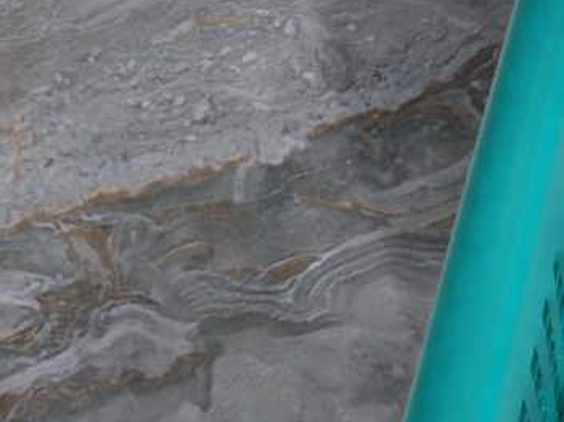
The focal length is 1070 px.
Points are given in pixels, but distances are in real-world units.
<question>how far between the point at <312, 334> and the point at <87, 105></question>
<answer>Around 3.8in.</answer>
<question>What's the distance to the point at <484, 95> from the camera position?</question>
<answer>About 12.0in from the camera.</answer>
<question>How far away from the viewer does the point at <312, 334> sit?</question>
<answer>Roughly 10.9in from the viewpoint.</answer>
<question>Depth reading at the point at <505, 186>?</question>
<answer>The camera is 6.6in from the point at <505, 186>.</answer>
